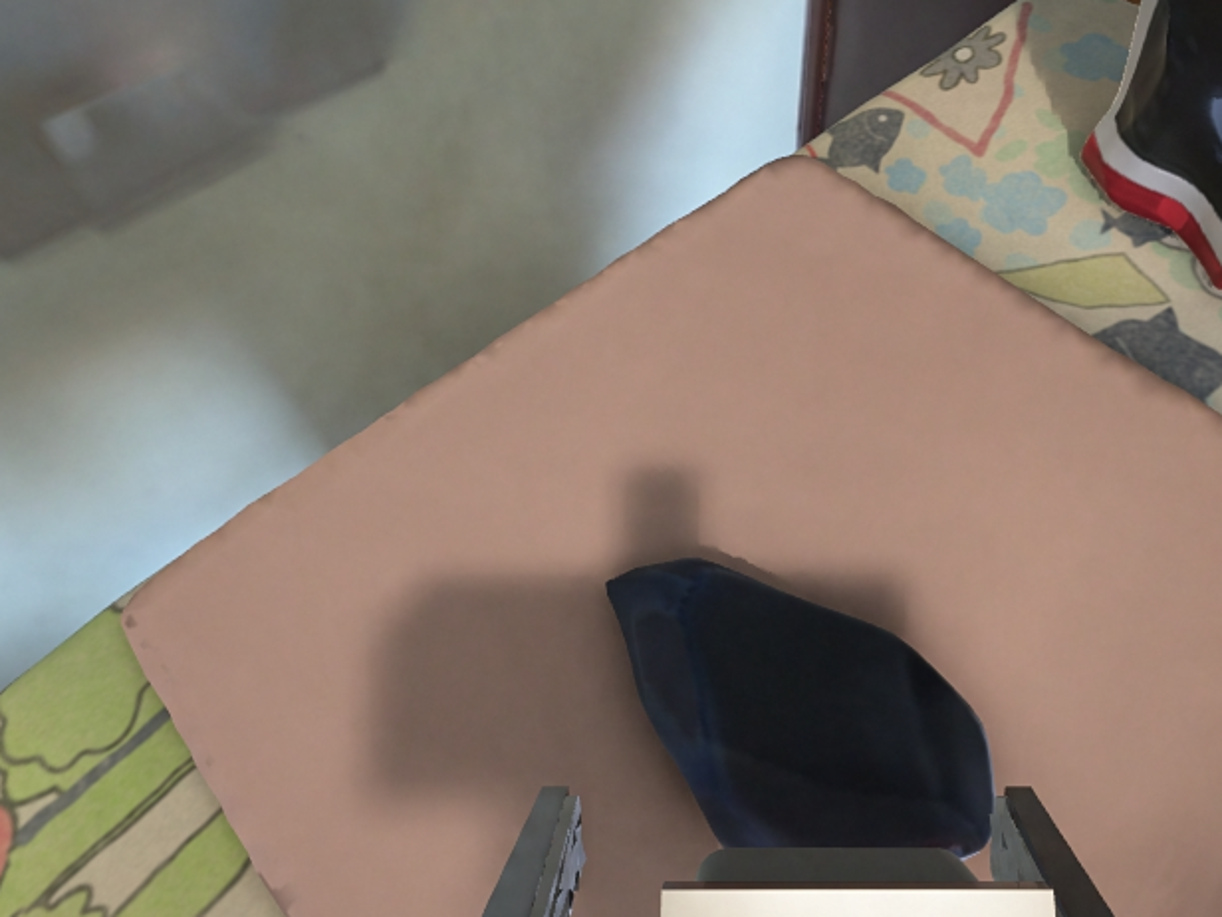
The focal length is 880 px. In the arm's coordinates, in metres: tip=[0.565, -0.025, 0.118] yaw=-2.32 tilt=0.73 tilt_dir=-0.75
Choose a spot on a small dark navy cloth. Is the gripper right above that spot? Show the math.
Small dark navy cloth: at (804, 751)
Going straight down, the gripper lands at: (766, 878)
Gap right in the image ≈ 0.012 m
Gap up in the image ≈ 0.031 m
Image right, in the arm's axes = (cos(yaw), sin(yaw)) = (cos(-2.32), sin(-2.32)) = (-0.681, -0.732)
Image up, in the arm's axes = (-sin(yaw), cos(yaw)) = (0.732, -0.681)
Move = gap right * image right + gap up * image up = 0.012 * (-0.681, -0.732) + 0.031 * (0.732, -0.681) = (0.015, -0.030) m
New position = tip + move = (0.565, -0.025) + (0.015, -0.030) = (0.580, -0.055) m
Distance to move = sqrt(0.015^2 + (-0.030)^2) = 0.034 m
Lined up (within 0.02 m)? 0.034 >= 0.02, so no
